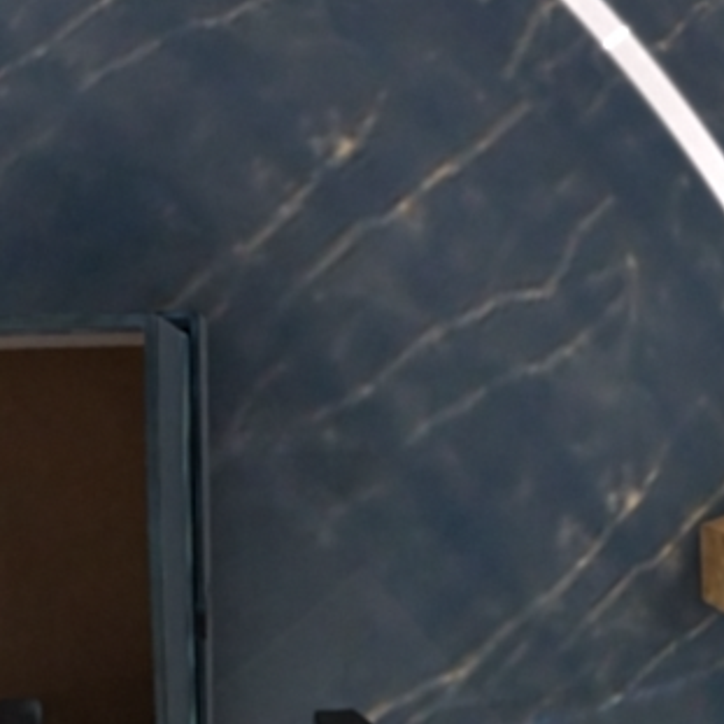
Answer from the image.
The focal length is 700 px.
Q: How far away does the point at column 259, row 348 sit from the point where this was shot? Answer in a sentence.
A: The point at column 259, row 348 has a depth from the camera of 20.1 cm.
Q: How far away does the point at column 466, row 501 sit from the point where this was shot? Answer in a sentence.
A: The point at column 466, row 501 has a depth from the camera of 21.3 cm.
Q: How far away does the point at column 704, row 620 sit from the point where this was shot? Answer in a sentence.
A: The point at column 704, row 620 has a depth from the camera of 23.3 cm.
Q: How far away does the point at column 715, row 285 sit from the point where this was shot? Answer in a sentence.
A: The point at column 715, row 285 has a depth from the camera of 23.2 cm.
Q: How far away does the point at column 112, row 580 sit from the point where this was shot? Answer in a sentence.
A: The point at column 112, row 580 has a depth from the camera of 17.9 cm.
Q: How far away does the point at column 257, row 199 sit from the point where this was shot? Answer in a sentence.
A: The point at column 257, row 199 has a depth from the camera of 20.1 cm.
